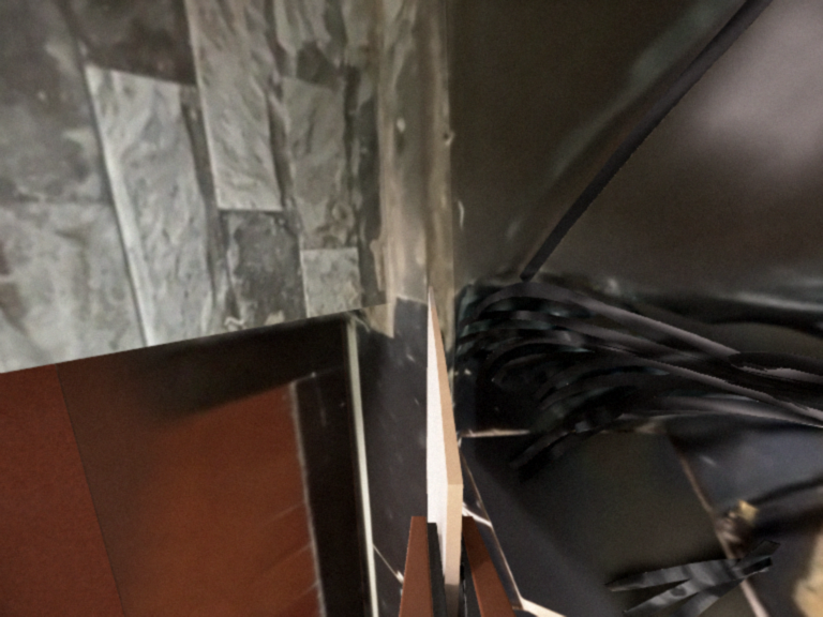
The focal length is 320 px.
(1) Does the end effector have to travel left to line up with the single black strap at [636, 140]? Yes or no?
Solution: no
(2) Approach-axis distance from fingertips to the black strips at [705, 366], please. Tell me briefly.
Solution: Around 8 cm to go.
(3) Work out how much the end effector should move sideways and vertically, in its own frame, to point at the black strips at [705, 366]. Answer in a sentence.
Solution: To center the black strips at [705, 366] on the tool axis, the gripper moves 15 cm right and 5 cm up.
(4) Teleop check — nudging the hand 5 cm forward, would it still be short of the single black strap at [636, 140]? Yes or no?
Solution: yes
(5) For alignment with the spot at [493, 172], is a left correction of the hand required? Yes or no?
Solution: no
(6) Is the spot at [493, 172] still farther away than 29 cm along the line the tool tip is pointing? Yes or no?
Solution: no
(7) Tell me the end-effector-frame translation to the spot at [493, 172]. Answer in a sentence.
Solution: In the gripper's own frame, the offset from the fingertips to the spot at [493, 172] is 6 cm right, 19 cm up and 17 cm forward.
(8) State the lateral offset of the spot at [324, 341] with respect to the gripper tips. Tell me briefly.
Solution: Should be 14 cm left.
